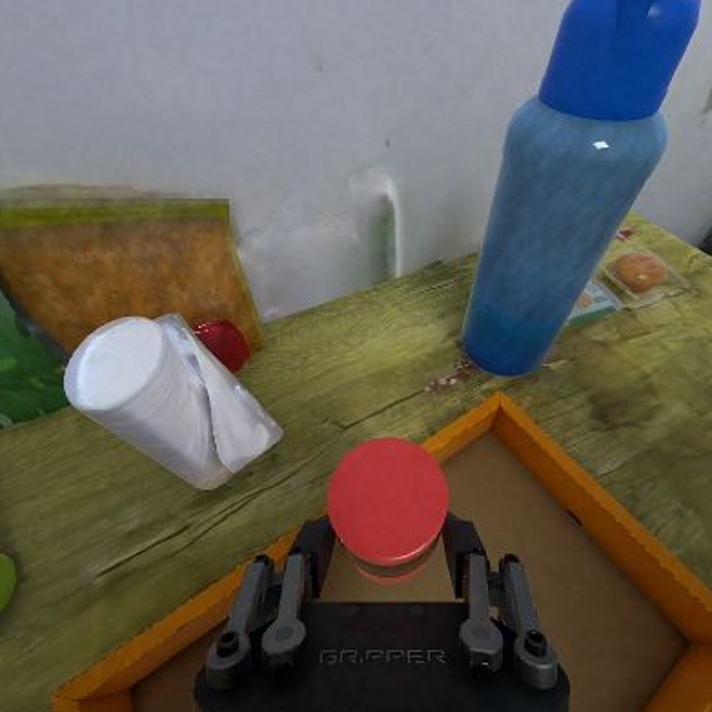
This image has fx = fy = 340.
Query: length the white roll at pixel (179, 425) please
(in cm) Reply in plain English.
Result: Physically, the white roll at pixel (179, 425) is about 16.3 centimeters in length.
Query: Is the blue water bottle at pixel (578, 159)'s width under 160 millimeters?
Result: yes
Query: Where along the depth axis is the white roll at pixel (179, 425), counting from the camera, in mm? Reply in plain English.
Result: The depth of the white roll at pixel (179, 425) is 251 millimeters.
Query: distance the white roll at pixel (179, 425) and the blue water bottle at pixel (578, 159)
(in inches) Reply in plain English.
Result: The distance from the white roll at pixel (179, 425) to the blue water bottle at pixel (578, 159) is 12.8 inches.
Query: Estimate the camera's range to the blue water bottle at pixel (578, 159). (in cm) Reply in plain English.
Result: The blue water bottle at pixel (578, 159) appears at a camera distance of 21.3 centimeters.
